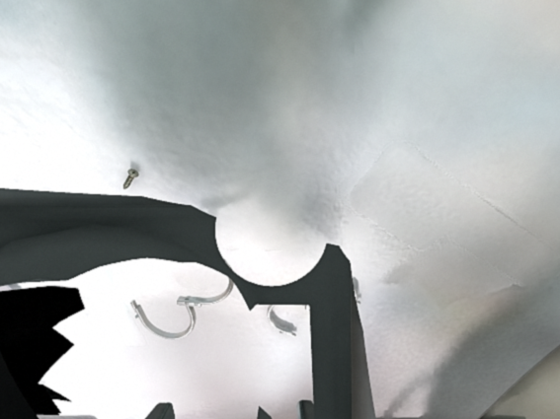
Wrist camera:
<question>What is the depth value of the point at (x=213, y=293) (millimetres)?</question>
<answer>244 mm.</answer>
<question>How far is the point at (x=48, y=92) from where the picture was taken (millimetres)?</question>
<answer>170 mm.</answer>
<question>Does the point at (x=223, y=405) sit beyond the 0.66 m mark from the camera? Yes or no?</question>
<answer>No.</answer>
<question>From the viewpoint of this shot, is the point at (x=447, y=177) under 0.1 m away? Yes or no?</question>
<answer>No.</answer>
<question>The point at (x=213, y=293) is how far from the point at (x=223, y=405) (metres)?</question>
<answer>0.140 m.</answer>
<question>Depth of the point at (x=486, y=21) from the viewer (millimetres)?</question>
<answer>150 mm.</answer>
